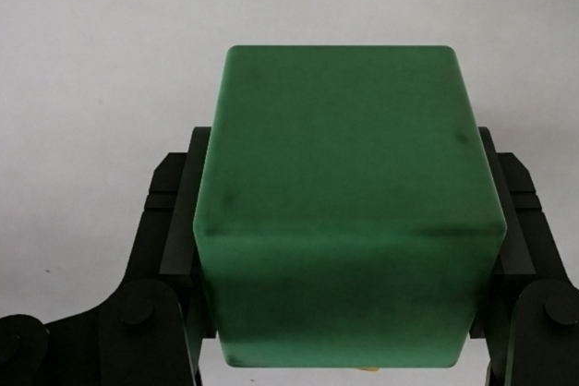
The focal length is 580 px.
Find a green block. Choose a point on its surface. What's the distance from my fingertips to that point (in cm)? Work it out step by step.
Where the fingertips would meet: pixel (339, 169), depth ≈ 12.4 cm
Green block: pixel (392, 189), depth ≈ 8.9 cm
Forward = object depth - fingertip depth = 8.9 - 12.4 = -3.5 cm
Right of the fingertips ≈ 0.7 cm
Down from the fingertips ≈ 0.0 cm
Total distance = √(forward² + right² + down²) = √((-3.5)² + 0.7² + 0.0²) = 3.6 cm
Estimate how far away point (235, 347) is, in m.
0.109
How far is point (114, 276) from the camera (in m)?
0.358
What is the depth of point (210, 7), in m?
0.228
